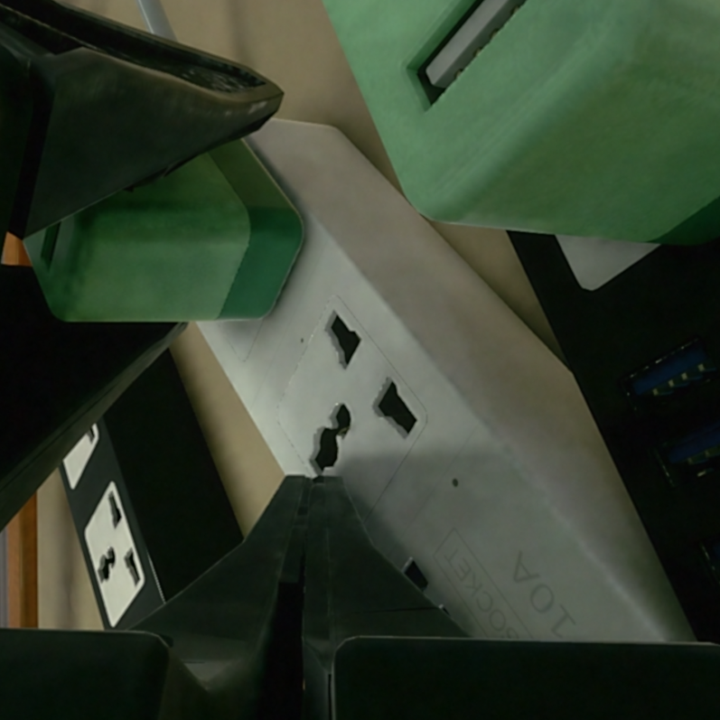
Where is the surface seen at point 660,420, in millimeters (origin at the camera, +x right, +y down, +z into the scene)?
(38, 8, 103)

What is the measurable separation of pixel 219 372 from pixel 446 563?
13.5 centimetres

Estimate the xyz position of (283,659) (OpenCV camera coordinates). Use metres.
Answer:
(-0.009, 0.037, 0.099)

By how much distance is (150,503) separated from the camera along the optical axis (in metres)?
0.235

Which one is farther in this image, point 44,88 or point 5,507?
point 5,507

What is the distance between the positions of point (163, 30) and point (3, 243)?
6.05 inches

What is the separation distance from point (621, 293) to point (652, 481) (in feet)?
0.080

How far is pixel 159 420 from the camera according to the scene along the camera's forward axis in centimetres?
25.5

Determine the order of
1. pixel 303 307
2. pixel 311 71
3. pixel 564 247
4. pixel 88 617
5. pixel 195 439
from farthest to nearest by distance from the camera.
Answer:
pixel 88 617 > pixel 195 439 > pixel 311 71 > pixel 303 307 > pixel 564 247

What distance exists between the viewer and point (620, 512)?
12.2 centimetres

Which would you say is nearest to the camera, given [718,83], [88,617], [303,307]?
[718,83]

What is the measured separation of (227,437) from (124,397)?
0.037 m

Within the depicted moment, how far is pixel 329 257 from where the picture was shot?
0.154m

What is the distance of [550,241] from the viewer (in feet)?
0.375

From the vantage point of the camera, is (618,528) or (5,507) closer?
(618,528)

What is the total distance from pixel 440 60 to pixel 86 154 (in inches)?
1.90

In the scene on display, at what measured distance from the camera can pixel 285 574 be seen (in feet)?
0.329

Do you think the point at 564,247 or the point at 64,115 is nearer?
the point at 64,115

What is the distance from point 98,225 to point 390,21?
77 mm

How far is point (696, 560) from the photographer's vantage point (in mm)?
100

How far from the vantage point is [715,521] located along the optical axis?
0.098 meters

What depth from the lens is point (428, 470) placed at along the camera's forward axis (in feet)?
0.445

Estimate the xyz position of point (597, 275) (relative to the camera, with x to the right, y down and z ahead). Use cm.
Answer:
(3.2, -1.1, 10.9)
